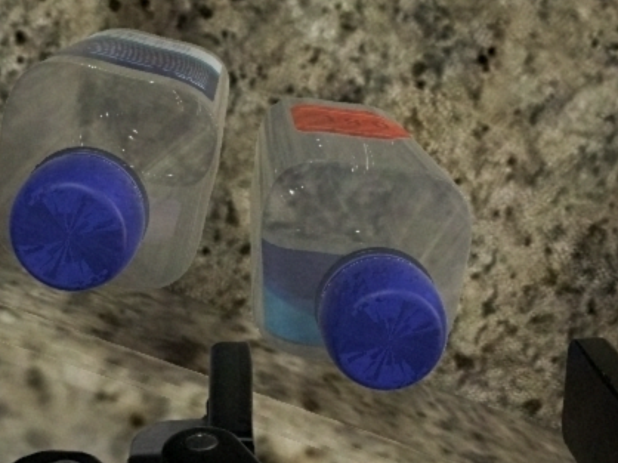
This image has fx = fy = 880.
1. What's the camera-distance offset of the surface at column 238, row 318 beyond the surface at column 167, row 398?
Approximately 11.1 centimeters.
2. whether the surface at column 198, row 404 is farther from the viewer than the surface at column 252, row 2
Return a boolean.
False
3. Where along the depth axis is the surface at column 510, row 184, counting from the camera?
Approximately 39.0 centimeters.
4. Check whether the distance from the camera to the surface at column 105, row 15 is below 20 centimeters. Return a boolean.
False
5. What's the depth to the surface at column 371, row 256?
Approximately 22.2 centimeters.
